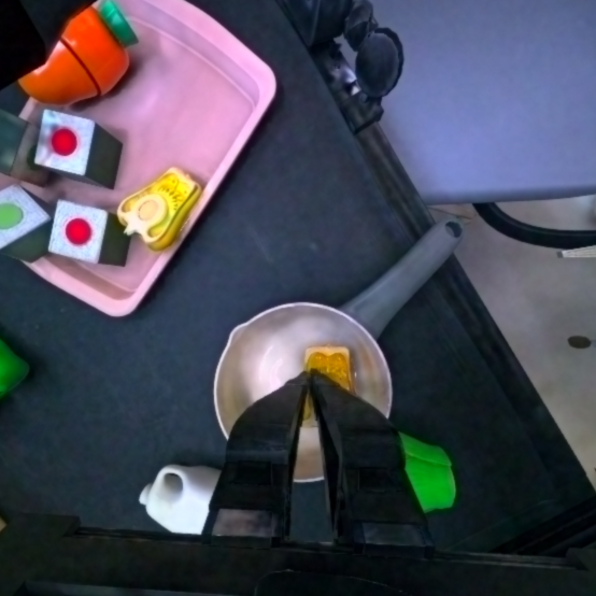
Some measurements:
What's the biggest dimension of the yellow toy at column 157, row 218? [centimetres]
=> 5.7 cm
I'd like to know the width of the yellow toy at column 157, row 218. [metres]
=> 0.041 m
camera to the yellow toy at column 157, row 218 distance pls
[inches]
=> 5.7 in
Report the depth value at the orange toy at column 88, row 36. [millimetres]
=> 132 mm
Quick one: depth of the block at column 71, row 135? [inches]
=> 5.6 in
